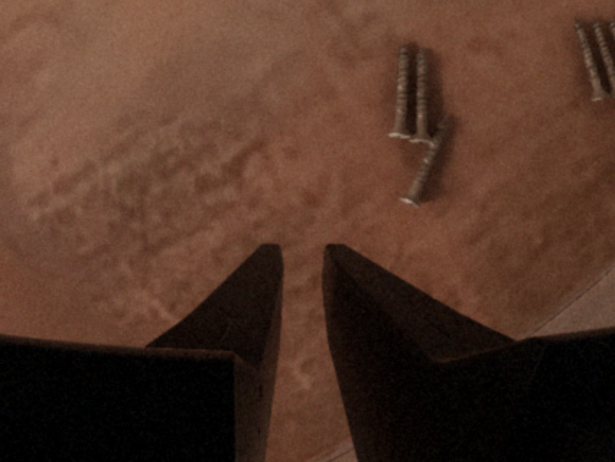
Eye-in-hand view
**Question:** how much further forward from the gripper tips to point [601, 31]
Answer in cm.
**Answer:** 5.4 centimeters

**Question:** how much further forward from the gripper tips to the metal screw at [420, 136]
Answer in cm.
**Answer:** 4.3 centimeters

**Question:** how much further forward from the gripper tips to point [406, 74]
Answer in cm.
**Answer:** 5.0 centimeters

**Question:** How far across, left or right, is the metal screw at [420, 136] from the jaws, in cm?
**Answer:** Right by 3.9 centimeters

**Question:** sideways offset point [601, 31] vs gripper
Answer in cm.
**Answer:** Right by 11.0 centimeters

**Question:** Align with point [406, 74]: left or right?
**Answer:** Right

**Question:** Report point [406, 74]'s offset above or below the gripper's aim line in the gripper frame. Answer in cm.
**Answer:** Up by 3.6 centimeters

